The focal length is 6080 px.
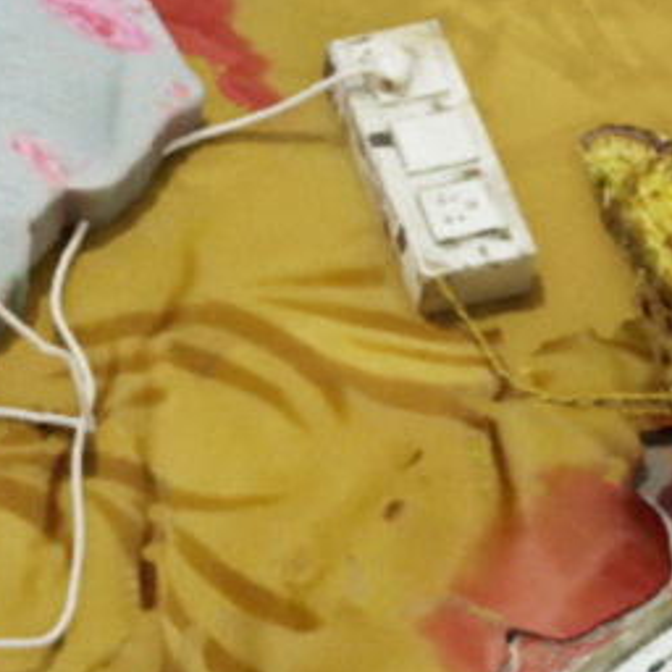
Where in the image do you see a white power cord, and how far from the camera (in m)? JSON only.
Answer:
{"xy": [87, 395], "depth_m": 4.156}

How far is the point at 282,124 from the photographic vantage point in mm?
4346

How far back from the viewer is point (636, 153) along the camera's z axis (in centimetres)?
431.0

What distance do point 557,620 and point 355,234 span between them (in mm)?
348

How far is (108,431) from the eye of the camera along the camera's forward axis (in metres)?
4.169

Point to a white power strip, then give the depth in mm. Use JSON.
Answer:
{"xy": [460, 237], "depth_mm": 4237}

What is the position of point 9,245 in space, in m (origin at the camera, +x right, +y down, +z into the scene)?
(-0.225, -0.062, 4.191)

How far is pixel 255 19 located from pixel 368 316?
0.900 feet

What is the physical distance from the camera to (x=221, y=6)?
14.457 ft

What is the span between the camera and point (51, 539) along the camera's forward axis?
13.520 feet

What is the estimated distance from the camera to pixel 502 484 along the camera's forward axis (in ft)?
13.681

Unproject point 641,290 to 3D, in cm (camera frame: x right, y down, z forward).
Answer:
(21.5, -3.2, 427.8)

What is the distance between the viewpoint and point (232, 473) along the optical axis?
4.164 metres

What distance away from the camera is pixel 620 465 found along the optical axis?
4.188 metres

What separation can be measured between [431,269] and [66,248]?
0.844 ft

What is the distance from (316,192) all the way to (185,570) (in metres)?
0.344
